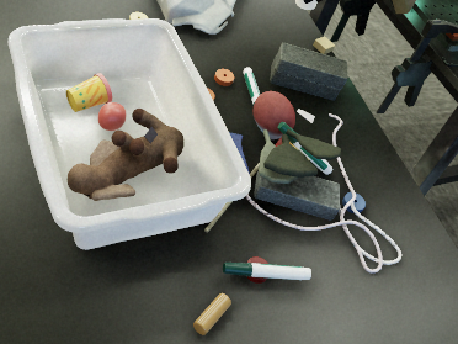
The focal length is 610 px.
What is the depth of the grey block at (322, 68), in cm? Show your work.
Actual size ≈ 13.4 cm
Edge pixels: (277, 56), (348, 76)
Size in pixels = √((348 − 277)² + (76 − 56)²) = 74 px
Distance from the camera = focal length × actual size / size in pixels = 610 × 13.4 / 74 = 110.5 cm
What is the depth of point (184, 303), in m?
0.780
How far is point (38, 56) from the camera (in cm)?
94.8
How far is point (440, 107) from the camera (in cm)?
243.5
